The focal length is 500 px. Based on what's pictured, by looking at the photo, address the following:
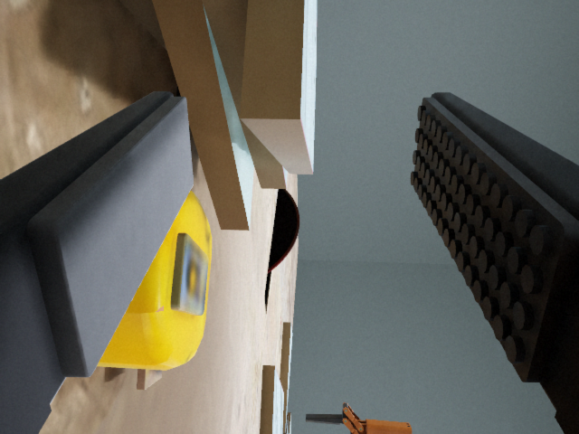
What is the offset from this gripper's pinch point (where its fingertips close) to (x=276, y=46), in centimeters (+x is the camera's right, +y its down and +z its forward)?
(-0.6, -3.1, 2.9)

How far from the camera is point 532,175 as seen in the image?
6.0 centimetres

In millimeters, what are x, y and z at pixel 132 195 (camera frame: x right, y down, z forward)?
(-23, -3, 72)

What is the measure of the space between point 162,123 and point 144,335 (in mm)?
72

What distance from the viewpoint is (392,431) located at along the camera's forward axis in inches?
35.32

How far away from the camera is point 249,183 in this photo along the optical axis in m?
0.27

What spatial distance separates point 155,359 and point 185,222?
1.69 inches

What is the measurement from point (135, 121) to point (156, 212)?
16 millimetres

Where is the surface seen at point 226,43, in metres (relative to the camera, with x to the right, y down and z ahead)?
(-0.023, -0.062, 0.179)

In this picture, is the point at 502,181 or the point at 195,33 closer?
the point at 502,181

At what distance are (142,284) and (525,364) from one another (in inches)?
4.04

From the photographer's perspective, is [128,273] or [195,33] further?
[195,33]

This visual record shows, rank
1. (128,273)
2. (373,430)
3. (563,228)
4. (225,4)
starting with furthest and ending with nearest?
(373,430)
(225,4)
(128,273)
(563,228)

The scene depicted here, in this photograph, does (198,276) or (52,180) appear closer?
(52,180)

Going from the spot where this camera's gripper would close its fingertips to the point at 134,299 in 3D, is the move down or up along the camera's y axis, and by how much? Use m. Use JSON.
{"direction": "down", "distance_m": 0.040}

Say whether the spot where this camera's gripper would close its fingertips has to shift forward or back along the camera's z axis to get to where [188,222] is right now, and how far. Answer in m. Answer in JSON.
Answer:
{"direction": "forward", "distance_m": 0.051}

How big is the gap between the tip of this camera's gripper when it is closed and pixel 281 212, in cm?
70.9

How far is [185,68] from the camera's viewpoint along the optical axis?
18.3cm

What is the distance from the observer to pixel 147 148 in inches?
3.11

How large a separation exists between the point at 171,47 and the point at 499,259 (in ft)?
0.48

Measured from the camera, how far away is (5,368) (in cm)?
4.6

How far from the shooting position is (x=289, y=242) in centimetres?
76.8

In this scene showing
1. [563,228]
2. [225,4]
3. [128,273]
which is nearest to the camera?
[563,228]

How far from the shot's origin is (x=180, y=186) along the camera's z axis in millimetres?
101

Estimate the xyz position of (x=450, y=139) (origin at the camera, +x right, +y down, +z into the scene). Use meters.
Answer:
(0.027, -0.013, 0.084)

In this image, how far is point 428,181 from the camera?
96 mm

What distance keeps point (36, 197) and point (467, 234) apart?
5.7cm
